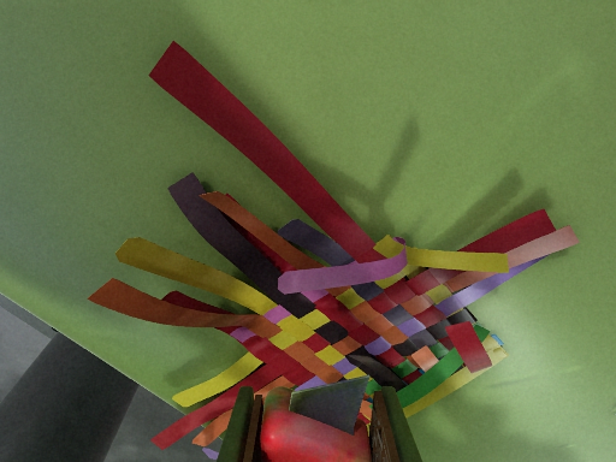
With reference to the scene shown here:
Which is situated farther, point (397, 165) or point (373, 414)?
point (397, 165)

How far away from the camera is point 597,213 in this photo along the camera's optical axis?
16.9 centimetres

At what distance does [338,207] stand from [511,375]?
0.632 ft

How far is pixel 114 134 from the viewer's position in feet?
0.481

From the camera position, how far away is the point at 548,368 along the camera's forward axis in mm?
234

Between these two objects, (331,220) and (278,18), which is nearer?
(278,18)

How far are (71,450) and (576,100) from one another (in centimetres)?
58.0

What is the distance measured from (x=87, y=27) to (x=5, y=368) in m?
1.882

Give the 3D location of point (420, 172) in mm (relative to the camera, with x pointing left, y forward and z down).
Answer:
(-53, 157, -27)

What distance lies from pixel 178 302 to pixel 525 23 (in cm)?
19.1

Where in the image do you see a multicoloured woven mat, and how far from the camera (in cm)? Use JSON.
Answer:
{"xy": [300, 355], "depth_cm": 21.9}

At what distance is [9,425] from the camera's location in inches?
15.66

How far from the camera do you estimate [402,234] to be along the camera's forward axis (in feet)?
0.574

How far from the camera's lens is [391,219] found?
0.170m

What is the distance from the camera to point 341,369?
22.8 cm

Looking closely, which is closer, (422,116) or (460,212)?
(422,116)

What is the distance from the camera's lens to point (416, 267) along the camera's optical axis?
18.0cm

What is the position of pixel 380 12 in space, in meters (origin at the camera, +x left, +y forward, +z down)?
(-0.027, 0.124, -0.081)
